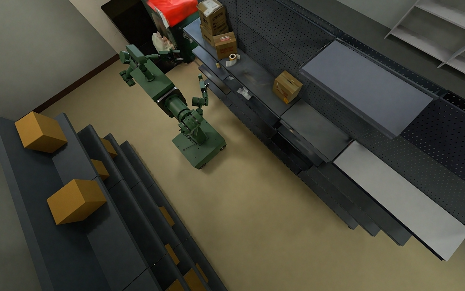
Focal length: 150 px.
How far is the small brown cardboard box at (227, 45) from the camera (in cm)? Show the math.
Real span ≈ 21.5 cm
Edges: (215, 48), (236, 43)
Span in pixels = √((236 − 215)² + (48 − 43)²) = 22 px
Distance = focal length × real span / span in pixels = 150 × 21.5 / 22 = 146.6 cm
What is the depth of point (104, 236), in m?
1.239
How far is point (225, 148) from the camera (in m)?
2.472
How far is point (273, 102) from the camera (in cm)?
146.1
